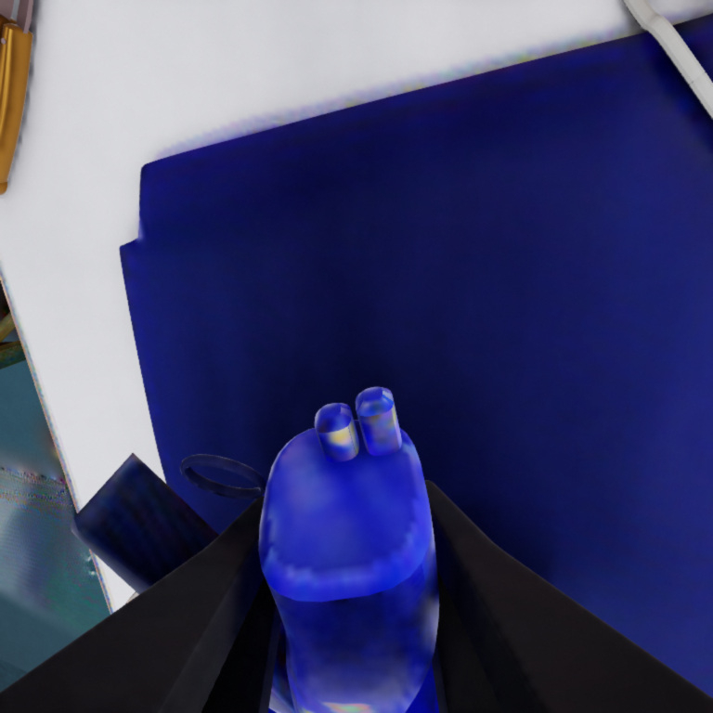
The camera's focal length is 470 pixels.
Prompt: Is the distance from the camera to the spot at pixel (198, 382) smaller than the distance from the camera to the spot at pixel (580, 397)? Yes or no?
Response: No

Prompt: Based on this photo, what's the distance between the spot at pixel (104, 96) and the spot at pixel (198, 382)?
Response: 11.4 cm

Prompt: Work out how far the spot at pixel (515, 556) is from the camera's viewpoint.
Response: 18.3 cm

Prompt: Which of the spot at pixel (104, 96) and the spot at pixel (283, 51) is at the greater distance from the camera?
Response: The spot at pixel (104, 96)

